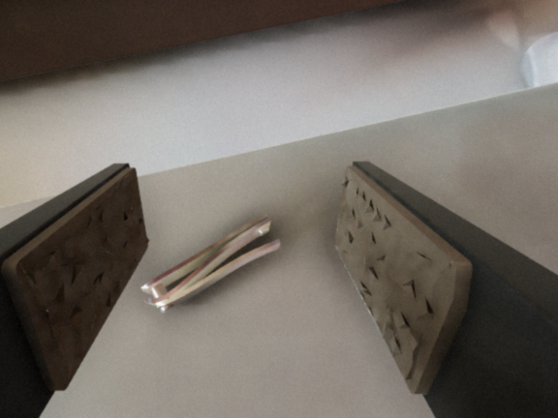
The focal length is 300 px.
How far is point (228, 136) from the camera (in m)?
0.67
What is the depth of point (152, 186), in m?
0.11
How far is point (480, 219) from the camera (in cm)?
10.3
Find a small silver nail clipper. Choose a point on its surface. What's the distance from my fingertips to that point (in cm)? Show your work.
Where the fingertips would meet: at (240, 208), depth ≈ 8.3 cm
Small silver nail clipper: at (240, 240), depth ≈ 9.3 cm
Ahead = object depth - fingertip depth = 9.3 - 8.3 = 1.0 cm
Right of the fingertips ≈ 0.0 cm
Down from the fingertips ≈ 1.0 cm
Straight-line distance = √(ahead² + right² + down²) = √(1.0² + 0.0² + 1.0²) = 1.4 cm
